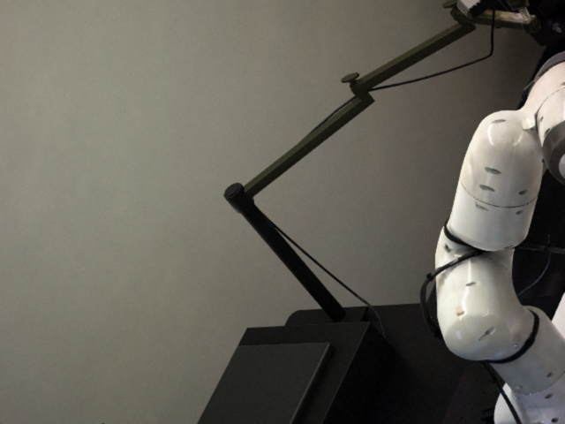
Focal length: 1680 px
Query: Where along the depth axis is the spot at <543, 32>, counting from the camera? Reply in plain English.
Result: The spot at <543, 32> has a depth from the camera of 4.23 meters.
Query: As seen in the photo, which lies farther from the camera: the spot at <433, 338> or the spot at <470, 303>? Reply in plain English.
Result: Of the spot at <433, 338> and the spot at <470, 303>, the camera is farther from the spot at <433, 338>.
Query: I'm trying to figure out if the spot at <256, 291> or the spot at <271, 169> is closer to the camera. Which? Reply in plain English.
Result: Of the spot at <256, 291> and the spot at <271, 169>, the lower depth value goes to the spot at <271, 169>.
